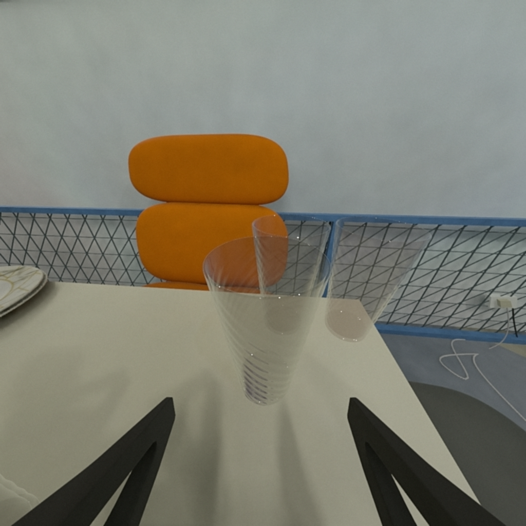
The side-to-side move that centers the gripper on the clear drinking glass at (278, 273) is 0.6 inches right.
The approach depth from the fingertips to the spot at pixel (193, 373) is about 3.6 inches.
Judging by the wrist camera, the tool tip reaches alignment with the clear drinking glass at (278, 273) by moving up.
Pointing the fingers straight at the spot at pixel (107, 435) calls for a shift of 5.3 inches left and 3.5 inches down.
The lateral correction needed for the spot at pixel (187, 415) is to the left.
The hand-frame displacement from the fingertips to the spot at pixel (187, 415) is 2.8 inches left, 3.4 inches down and 2.1 inches forward.
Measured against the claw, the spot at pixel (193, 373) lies left.
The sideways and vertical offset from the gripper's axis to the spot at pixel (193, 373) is 3.1 inches left and 3.0 inches down.
